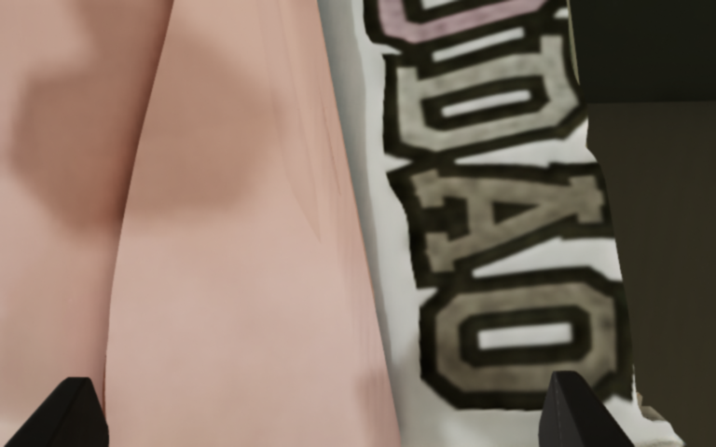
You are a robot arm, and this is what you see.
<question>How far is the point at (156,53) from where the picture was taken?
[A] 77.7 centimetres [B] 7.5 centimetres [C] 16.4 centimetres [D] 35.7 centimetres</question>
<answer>[C]</answer>
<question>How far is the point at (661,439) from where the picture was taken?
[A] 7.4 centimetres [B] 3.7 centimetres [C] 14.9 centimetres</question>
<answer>[C]</answer>
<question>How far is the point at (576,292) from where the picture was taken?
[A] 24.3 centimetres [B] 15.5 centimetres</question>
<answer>[B]</answer>
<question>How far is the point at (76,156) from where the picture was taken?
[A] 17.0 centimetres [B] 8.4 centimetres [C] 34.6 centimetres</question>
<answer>[A]</answer>
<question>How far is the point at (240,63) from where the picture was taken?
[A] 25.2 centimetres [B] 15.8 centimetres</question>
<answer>[B]</answer>
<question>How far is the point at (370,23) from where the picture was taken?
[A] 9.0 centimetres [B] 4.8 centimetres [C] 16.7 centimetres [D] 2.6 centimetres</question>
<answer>[C]</answer>
